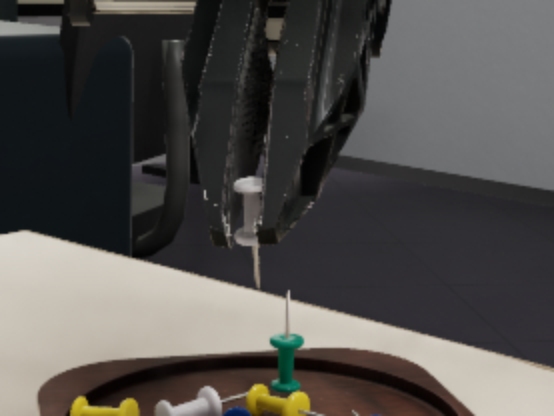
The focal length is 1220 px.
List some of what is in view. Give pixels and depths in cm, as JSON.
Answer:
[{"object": "green pushpin", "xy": [283, 345], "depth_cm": 27.9}, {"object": "yellow pushpin", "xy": [127, 415], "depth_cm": 25.3}, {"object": "white pushpin", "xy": [245, 233], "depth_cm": 24.6}]

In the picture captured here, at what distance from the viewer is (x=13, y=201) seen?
1.643 m

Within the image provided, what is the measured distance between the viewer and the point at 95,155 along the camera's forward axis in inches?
68.23

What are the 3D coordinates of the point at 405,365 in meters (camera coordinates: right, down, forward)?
(0.031, 0.038, 0.294)

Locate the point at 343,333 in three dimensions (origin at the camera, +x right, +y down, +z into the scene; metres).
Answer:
(0.020, 0.037, 0.367)

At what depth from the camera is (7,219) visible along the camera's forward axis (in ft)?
5.381

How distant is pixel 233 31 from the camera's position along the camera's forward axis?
9.97 inches

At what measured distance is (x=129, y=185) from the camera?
1791 millimetres

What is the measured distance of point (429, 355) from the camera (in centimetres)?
34.8

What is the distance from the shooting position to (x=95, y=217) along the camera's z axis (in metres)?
1.751

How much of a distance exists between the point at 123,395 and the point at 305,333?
0.317 feet

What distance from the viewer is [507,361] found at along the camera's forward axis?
0.344 m
